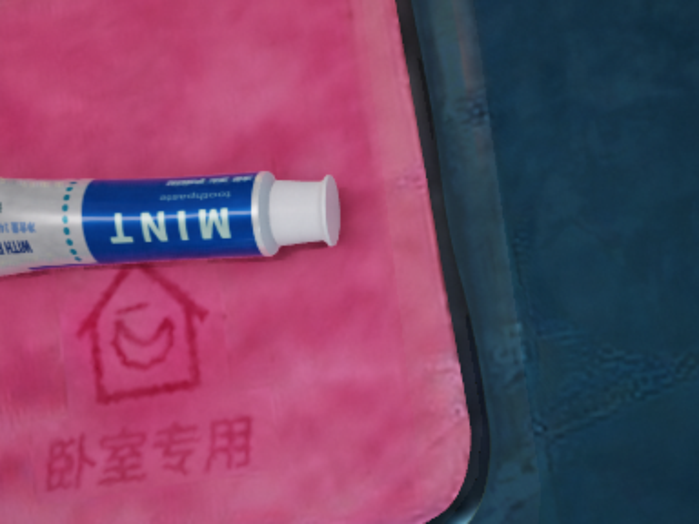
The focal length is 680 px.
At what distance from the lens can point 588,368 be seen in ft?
0.980

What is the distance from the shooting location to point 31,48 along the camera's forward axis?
0.339m

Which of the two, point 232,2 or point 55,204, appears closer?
point 55,204

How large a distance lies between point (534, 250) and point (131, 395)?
0.198m

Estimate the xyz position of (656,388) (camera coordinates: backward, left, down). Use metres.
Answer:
(-0.294, -0.131, 0.054)

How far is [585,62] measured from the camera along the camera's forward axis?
0.997ft

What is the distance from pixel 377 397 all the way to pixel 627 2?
20.6 cm

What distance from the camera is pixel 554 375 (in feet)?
0.986

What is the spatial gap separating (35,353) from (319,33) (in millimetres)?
205

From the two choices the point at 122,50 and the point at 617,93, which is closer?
the point at 617,93

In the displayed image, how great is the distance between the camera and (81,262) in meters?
0.308

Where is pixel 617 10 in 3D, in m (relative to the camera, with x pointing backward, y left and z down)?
(-0.303, -0.118, -0.111)

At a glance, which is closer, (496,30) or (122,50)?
(496,30)

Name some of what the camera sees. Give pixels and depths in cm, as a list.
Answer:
- toothpaste tube (122, 219): 29.0 cm

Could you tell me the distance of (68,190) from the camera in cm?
30.0

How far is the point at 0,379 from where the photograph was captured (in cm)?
33.3

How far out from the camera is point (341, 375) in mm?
309

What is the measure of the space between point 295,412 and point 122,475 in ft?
0.290
